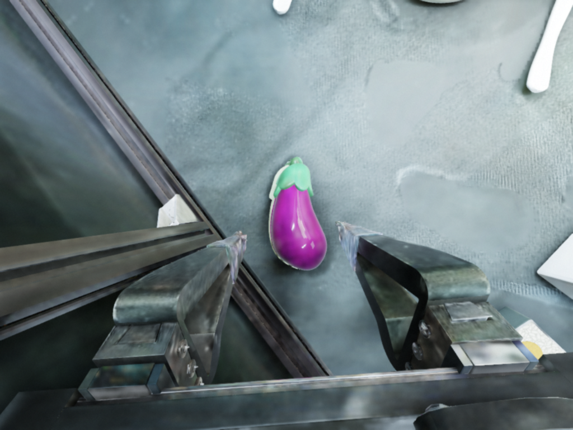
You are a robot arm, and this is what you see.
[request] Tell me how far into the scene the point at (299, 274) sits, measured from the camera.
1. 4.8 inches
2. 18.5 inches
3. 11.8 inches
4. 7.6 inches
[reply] 4
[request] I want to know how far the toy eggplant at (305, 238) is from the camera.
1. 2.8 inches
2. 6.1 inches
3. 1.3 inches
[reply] 2
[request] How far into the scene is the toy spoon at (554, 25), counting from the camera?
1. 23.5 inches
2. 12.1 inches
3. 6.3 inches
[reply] 3
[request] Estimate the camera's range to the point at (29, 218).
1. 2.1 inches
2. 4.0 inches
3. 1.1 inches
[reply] 2
